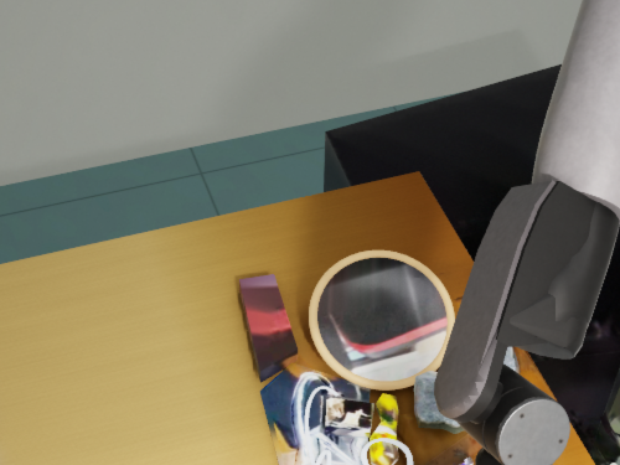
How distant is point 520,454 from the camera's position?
74.6 cm

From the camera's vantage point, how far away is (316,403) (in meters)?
1.122

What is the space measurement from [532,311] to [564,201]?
0.285ft

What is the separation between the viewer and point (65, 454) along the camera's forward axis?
107.8 cm

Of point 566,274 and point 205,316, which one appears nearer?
point 566,274

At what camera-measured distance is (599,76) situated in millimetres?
797

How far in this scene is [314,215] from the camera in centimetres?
133.7

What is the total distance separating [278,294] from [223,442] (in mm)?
196

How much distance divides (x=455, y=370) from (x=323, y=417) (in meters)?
0.374

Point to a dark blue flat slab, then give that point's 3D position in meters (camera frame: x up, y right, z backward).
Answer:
(290, 404), at (-0.182, -0.020, -1.121)

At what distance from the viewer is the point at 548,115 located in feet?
2.701

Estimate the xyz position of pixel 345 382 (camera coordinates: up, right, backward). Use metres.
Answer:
(-0.162, 0.038, -1.144)

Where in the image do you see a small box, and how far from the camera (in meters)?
(342, 413), 1.095 meters

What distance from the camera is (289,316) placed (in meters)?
1.215

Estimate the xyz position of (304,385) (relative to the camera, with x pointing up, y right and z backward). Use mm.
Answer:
(-164, -6, -1140)

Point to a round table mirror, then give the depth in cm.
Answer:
(352, 325), 116.1 cm

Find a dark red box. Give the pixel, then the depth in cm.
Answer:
(264, 334), 116.9 cm

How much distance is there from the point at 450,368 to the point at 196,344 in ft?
1.570

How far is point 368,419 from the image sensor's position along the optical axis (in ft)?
3.576

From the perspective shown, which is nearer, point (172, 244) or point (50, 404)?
point (50, 404)

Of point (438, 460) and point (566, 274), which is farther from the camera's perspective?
point (438, 460)
